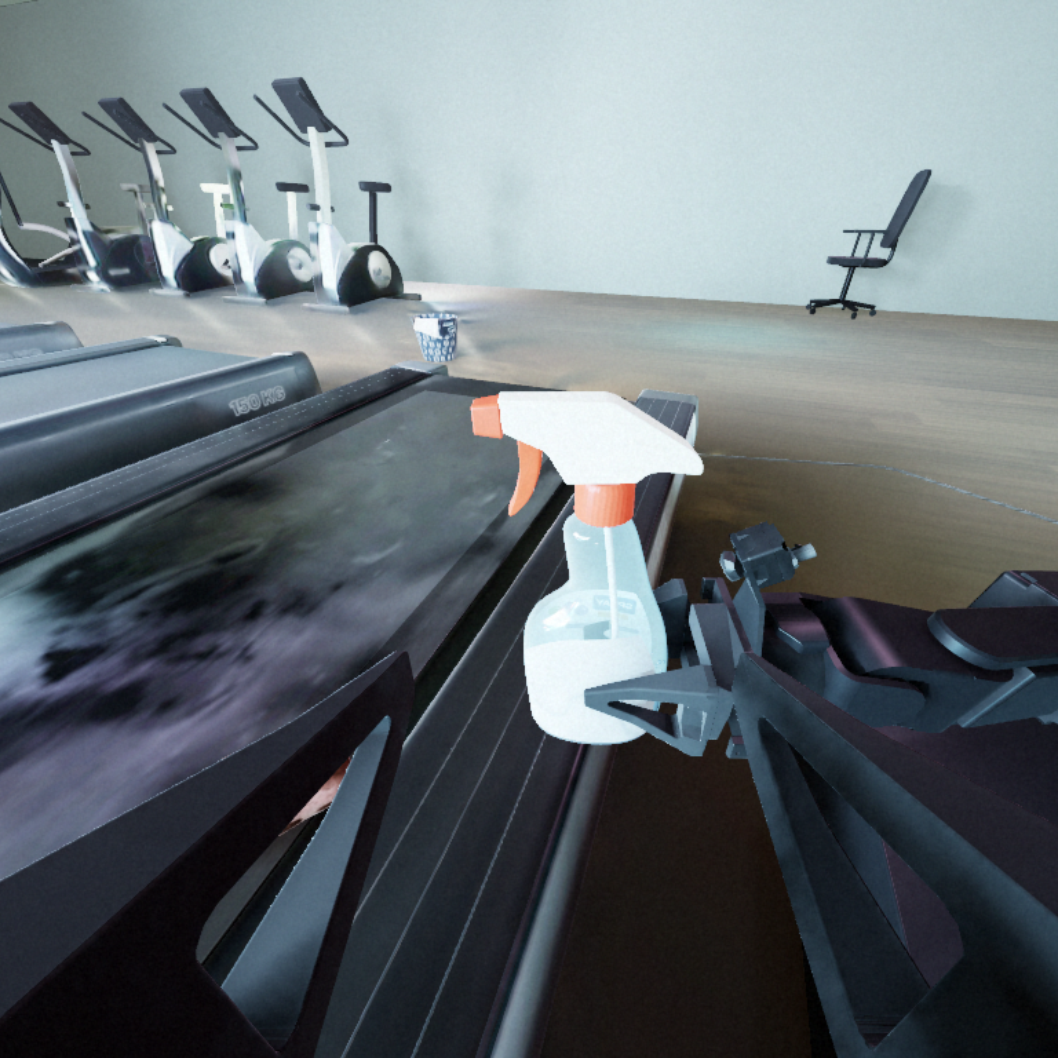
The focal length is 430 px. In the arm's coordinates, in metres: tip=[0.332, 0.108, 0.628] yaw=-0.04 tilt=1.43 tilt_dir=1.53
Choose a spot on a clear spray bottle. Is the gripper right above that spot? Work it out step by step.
Clear spray bottle: at (616, 646)
Spot straight below the gripper: (562, 1027)
Offset right in the image ≈ 0.028 m
Offset up in the image ≈ 0.099 m
Image right, in the arm's axes = (cos(yaw), sin(yaw)) = (cos(-0.04), sin(-0.04)) = (0.999, -0.040)
Image up, in the arm's axes = (-sin(yaw), cos(yaw)) = (0.040, 0.999)
Move = offset right * image right + offset up * image up = 0.028 * (0.999, -0.040) + 0.099 * (0.040, 0.999) = (0.032, 0.098) m
Goal = tip + move = (0.332, 0.108) + (0.032, 0.098) = (0.364, 0.206) m
Distance to move = sqrt(0.032^2 + 0.098^2) = 0.103 m
Lined up (within 0.02 m)? 0.103 >= 0.02, so no
